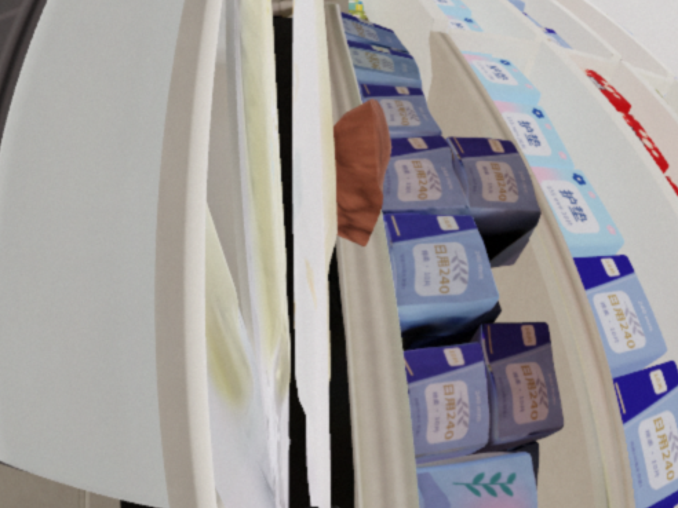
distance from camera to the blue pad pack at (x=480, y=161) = 48.4cm
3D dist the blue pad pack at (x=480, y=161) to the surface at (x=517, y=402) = 30.3cm
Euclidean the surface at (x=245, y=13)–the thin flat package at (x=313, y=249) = 7.5cm
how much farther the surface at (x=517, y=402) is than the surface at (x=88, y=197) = 23.3cm
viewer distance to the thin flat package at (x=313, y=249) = 9.9cm
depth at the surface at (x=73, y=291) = 10.2cm
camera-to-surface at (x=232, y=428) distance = 14.4cm
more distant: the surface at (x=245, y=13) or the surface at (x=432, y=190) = The surface at (x=432, y=190)
